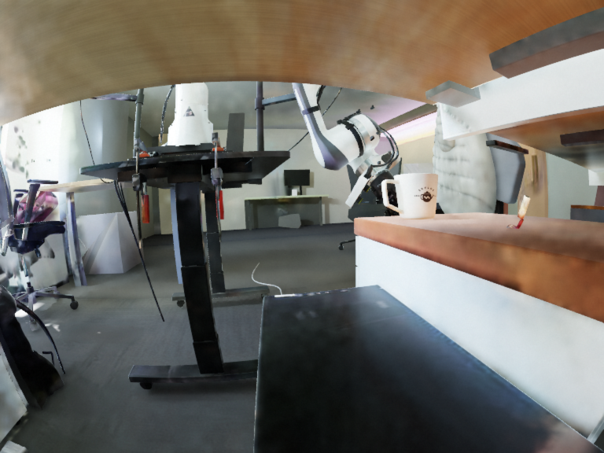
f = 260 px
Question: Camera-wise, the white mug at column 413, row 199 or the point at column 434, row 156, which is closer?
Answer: The white mug at column 413, row 199

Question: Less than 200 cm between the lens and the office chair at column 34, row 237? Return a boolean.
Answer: True

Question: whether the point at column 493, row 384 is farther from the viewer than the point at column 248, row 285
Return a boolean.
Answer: False

